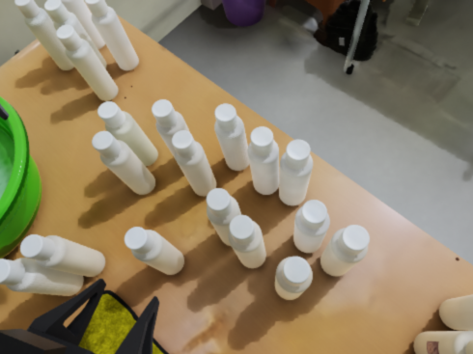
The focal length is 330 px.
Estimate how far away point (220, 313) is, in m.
0.436
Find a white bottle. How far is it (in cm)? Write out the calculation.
Position in the image: (343, 248)
Edges: (332, 237), (358, 263)
Apparent size = sqrt((358 - 332)**2 + (263 - 237)**2) = 37 px
True size ~ 3.6 cm
Distance = focal length * true size / apparent size = 330 * 3.6 / 37 = 32.1 cm
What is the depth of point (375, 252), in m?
0.439
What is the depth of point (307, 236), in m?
0.363
